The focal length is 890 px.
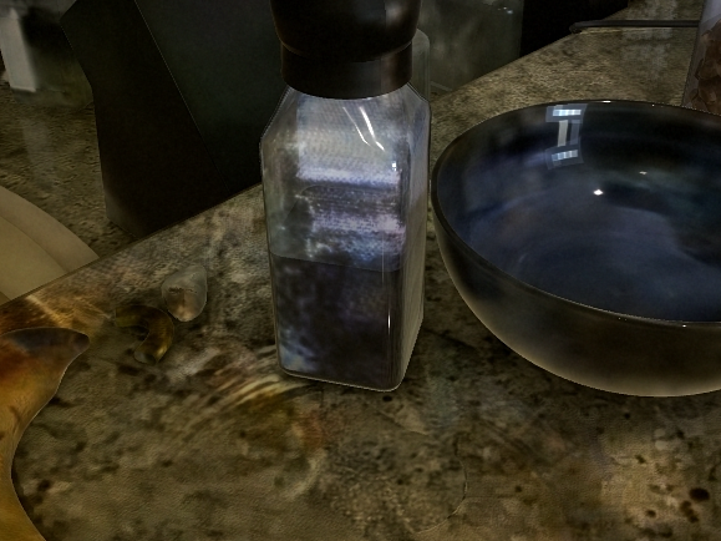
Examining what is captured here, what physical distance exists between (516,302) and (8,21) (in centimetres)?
65.6

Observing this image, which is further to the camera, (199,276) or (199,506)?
(199,276)

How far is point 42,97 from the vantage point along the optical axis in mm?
855

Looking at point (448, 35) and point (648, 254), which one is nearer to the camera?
point (648, 254)

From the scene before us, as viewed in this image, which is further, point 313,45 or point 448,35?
point 448,35

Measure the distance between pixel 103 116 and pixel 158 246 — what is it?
0.199 meters

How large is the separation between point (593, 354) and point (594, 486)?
0.168 ft

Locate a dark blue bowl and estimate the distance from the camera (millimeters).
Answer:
[551,210], 465 millimeters

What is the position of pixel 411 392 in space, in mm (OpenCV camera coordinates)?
(22, 52, 380)

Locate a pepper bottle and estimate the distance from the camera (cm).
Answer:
(318, 243), 34.0 cm

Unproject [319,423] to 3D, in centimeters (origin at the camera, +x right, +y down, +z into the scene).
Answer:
(-1.7, 6.3, 36.6)

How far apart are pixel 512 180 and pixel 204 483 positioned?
0.221 m

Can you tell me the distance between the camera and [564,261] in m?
0.439

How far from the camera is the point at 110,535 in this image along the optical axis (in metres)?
0.322

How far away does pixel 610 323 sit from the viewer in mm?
317

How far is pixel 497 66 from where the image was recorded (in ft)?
2.725

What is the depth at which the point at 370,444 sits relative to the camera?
356 millimetres

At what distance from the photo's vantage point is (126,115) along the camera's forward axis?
604 mm

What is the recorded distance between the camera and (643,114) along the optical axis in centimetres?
45.5
